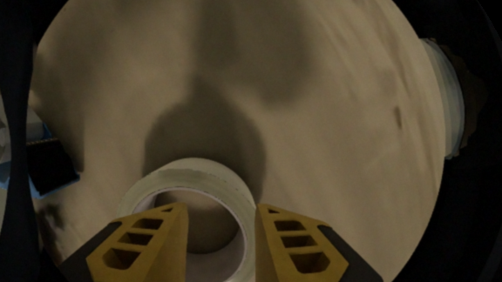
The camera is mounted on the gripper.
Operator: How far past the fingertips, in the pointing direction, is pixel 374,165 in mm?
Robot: 68
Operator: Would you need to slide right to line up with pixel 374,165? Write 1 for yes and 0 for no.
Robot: 1
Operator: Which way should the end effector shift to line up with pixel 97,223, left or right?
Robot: left
